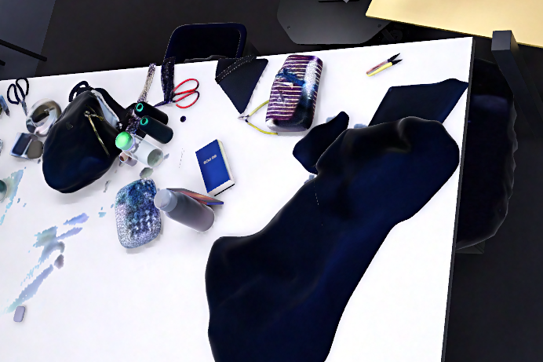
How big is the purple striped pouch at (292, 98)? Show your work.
Actual size ≈ 22.0 cm
Edges: (287, 131), (300, 55)
Size in pixels = √((300 − 287)² + (131 − 55)²) = 77 px
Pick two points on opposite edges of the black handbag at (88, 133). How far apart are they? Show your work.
Actual size ≈ 37.1 cm
Edges: (62, 193), (107, 92)
Size in pixels = √((107 − 62)² + (193 − 92)²) = 111 px
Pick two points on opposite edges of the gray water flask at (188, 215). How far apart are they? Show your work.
Actual size ≈ 7.6 cm
Edges: (184, 225), (196, 200)
Size in pixels = √((196 − 184)² + (225 − 200)²) = 28 px
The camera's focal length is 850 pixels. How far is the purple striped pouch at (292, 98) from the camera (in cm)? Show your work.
Depth = focal length × actual size ÷ size in pixels = 850 × 22.0 ÷ 77 = 242.9 cm
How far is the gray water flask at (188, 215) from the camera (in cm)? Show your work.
Depth = focal length × actual size ÷ size in pixels = 850 × 7.6 ÷ 28 = 230.7 cm
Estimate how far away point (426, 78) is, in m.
2.25
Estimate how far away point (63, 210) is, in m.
2.71
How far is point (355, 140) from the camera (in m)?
2.20
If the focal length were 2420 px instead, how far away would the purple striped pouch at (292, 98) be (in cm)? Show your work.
Depth = focal length × actual size ÷ size in pixels = 2420 × 22.0 ÷ 77 = 691.4 cm
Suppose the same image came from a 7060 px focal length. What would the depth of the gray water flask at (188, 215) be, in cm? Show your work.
Depth = focal length × actual size ÷ size in pixels = 7060 × 7.6 ÷ 28 = 1916.3 cm
